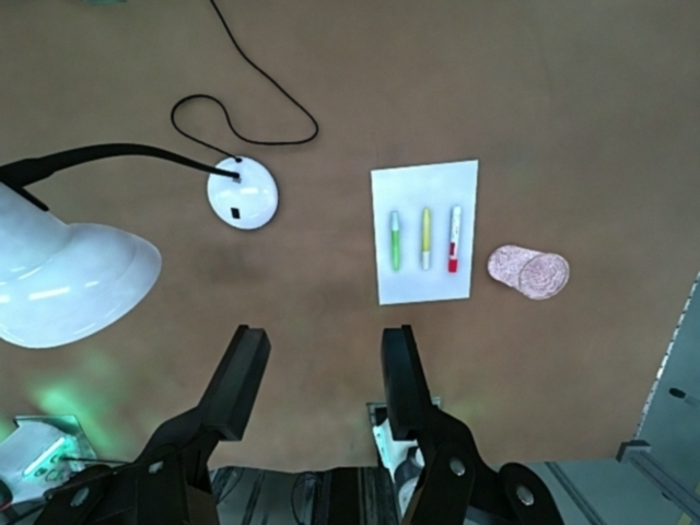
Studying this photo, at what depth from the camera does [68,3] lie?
35.4cm

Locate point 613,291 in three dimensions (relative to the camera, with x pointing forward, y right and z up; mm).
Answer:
(493, 619, -68)

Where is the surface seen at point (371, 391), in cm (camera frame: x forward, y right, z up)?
(56.8, 5.8, -34.8)

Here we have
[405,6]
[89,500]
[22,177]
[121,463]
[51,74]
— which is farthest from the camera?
[121,463]

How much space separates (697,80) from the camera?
1.259 ft

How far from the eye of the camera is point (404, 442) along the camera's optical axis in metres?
0.498

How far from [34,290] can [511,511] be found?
28.0cm

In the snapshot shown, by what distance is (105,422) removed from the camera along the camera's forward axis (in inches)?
23.44

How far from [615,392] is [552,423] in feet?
0.593

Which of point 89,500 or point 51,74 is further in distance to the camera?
point 51,74

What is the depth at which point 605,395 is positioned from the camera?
0.573 metres

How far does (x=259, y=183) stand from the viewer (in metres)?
0.401

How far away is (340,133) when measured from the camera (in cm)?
40.6

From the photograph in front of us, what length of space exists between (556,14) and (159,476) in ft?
2.319

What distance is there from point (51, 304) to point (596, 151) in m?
0.786

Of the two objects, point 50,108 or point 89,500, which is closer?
point 89,500

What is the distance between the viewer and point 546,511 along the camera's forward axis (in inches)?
2.41
